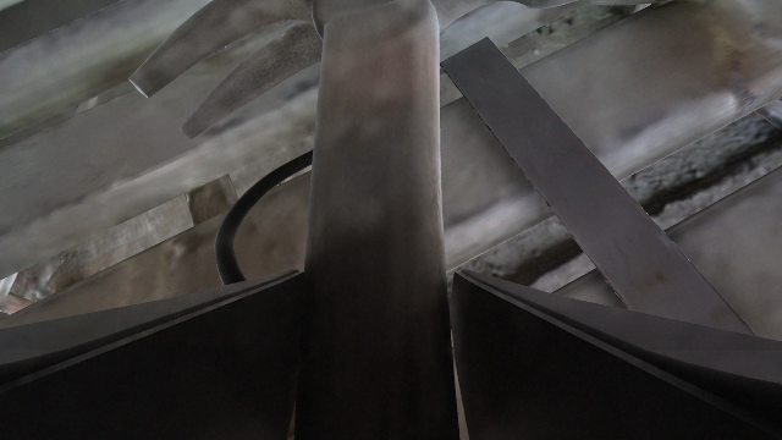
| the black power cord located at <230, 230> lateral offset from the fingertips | 4.8 cm to the left. |
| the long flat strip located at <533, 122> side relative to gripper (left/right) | Right. |
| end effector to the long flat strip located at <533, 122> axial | 10.4 cm. |
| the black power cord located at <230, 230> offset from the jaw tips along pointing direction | 5.1 cm. |
